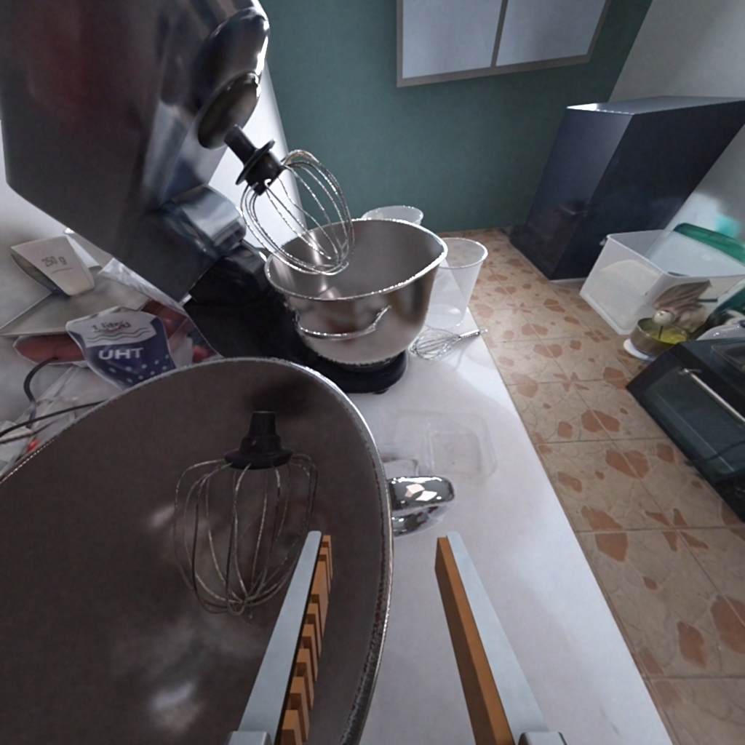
The Euclidean distance from the gripper fingertips to pixel (97, 96) is 349 mm.
Distance from the claw tips to pixel (204, 261) is estimated at 329 mm.
Pixel (28, 468) is at a depth of 145 mm.
Measured sideways from the fingers, the position of pixel (28, 468) is 210 mm to the left.
